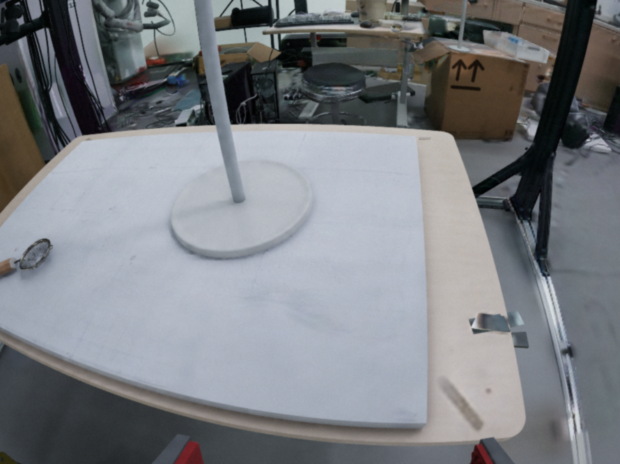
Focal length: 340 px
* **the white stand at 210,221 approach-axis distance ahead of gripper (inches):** 13.6
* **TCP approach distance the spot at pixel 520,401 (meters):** 0.181
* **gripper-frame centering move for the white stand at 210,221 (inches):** left 7.0 and up 2.5
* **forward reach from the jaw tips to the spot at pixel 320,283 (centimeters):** 28.0
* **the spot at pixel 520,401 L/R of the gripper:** right
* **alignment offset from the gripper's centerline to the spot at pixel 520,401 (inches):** right 7.3 and down 4.4
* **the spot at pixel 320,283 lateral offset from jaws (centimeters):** left 2.2
